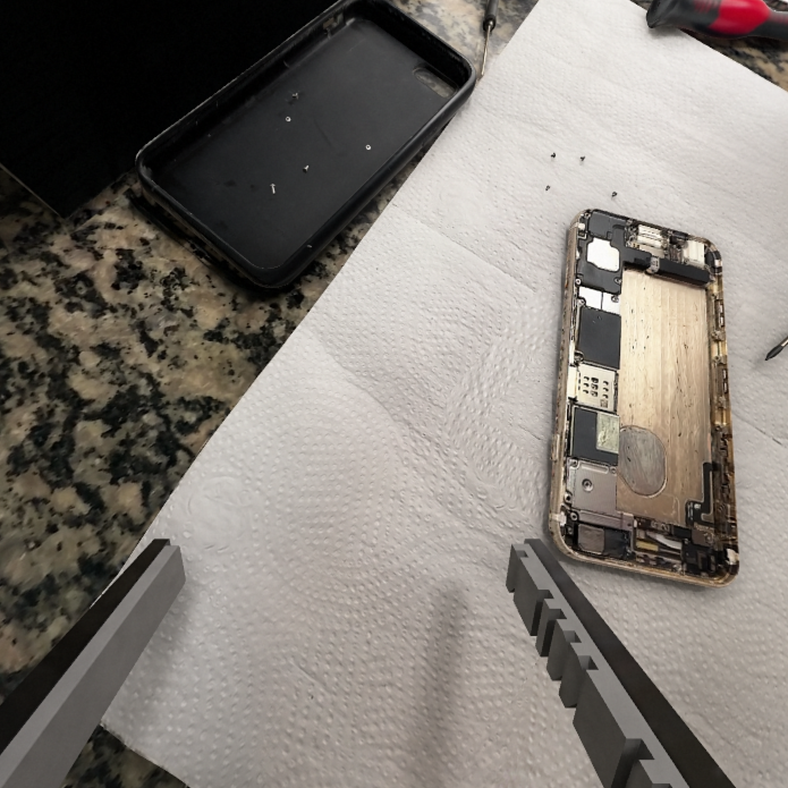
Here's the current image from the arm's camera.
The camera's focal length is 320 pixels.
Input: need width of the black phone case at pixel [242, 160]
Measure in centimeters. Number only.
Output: 7.2
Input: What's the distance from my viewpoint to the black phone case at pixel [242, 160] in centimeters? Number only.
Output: 13.0
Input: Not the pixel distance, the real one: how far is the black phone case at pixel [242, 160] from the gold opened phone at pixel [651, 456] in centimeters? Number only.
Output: 19.4
